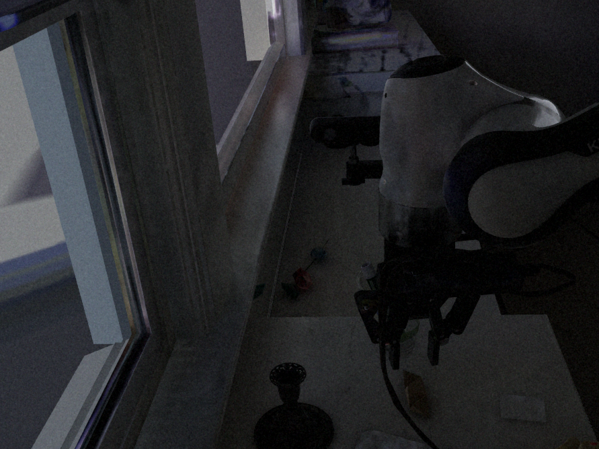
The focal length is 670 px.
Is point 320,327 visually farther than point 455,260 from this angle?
Yes

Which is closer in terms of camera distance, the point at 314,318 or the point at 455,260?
the point at 455,260

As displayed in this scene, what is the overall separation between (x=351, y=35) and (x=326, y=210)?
85.0cm

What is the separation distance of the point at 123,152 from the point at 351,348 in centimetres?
41.6

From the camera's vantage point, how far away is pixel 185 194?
761mm

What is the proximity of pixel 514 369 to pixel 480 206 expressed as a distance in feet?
1.334

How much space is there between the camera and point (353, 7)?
2288 millimetres

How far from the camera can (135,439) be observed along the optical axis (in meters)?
0.701

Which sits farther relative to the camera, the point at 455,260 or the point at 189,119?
the point at 189,119

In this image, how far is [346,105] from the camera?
7.027 ft

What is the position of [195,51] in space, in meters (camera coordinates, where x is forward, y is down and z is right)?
(0.790, -0.204, -0.123)

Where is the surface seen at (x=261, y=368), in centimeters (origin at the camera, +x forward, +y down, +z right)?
(89.5, 19.3, -5.1)

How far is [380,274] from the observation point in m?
0.624

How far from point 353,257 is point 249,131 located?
376 mm

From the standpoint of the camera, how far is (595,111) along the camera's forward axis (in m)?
0.489

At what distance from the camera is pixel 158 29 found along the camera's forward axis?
676 mm

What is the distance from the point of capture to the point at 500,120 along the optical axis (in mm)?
561
